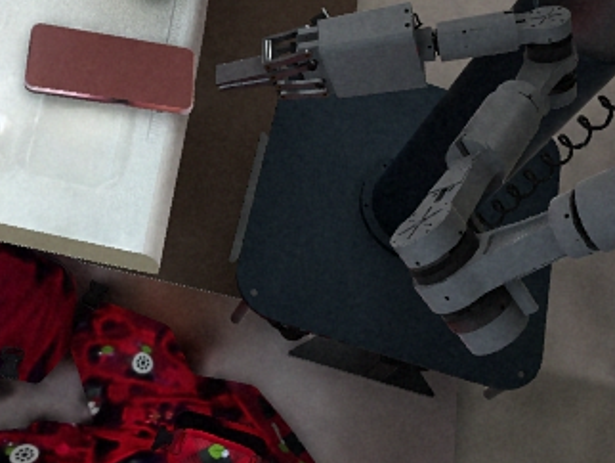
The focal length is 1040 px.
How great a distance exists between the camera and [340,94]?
109.0 centimetres

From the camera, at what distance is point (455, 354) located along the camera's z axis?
1.66 meters

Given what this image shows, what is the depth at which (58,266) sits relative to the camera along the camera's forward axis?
1687 millimetres

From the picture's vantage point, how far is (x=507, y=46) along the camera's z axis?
3.346ft

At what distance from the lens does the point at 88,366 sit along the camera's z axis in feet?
5.62

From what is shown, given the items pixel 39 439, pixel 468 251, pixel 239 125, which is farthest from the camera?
pixel 239 125

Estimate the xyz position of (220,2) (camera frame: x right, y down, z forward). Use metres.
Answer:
(-0.176, -0.462, 2.122)

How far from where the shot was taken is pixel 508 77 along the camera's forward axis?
1.31 meters

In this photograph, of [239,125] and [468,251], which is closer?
[468,251]

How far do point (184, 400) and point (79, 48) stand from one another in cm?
78.9

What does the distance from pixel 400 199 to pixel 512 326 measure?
0.77 meters

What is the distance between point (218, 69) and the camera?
3.569 ft

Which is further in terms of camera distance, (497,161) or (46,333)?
(46,333)

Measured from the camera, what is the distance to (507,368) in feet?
5.49

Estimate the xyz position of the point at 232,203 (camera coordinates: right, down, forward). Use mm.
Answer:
(-141, -51, 1940)

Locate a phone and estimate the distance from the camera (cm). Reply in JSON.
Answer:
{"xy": [140, 64], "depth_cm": 110.0}

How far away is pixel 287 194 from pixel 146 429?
0.44 meters

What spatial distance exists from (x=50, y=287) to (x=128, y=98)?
673 mm
